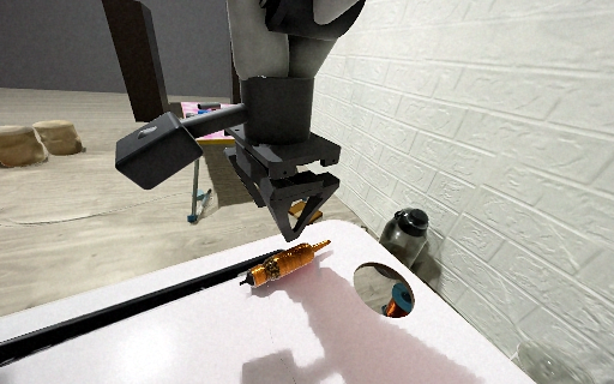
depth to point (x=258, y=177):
158 millimetres.
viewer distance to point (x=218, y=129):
145 millimetres.
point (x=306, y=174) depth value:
170 millimetres.
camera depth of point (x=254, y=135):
158 millimetres.
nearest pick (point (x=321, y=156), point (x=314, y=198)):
Point (x=321, y=156).
